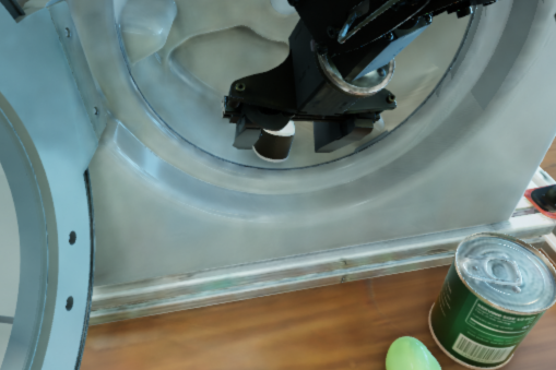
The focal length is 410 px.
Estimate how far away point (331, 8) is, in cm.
15.6
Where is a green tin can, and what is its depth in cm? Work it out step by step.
Location: (470, 341)
Opposite edges: (445, 352), (529, 244)
Apparent size = sqrt((529 - 445)^2 + (352 - 244)^2) = 137 px
Physical size: about 10.5 cm
Distance = focal length * physical size / apparent size = 410 * 10.5 / 137 = 31.4 cm
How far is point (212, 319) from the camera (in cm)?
34.6
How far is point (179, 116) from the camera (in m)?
0.312
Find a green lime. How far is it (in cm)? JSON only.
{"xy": [412, 362], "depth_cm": 28.3}
